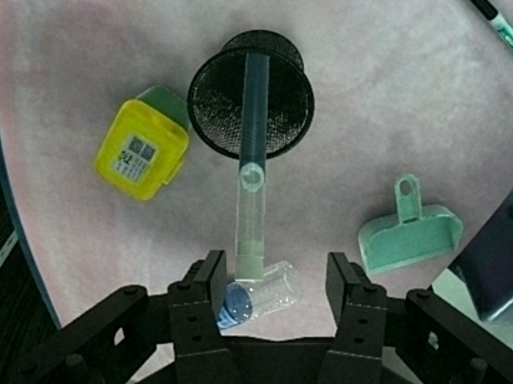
**Exercise: find the lateral displacement from the fingertips to the yellow lidded box at x=156, y=95. [centimetres] Round it.**
left by 11

**In this image, is the test tube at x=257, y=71 less than 39cm from the tips of the fingers?**
Yes

**With 40cm more along my pointing direction, would I still be short of the green dustpan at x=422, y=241?**
No

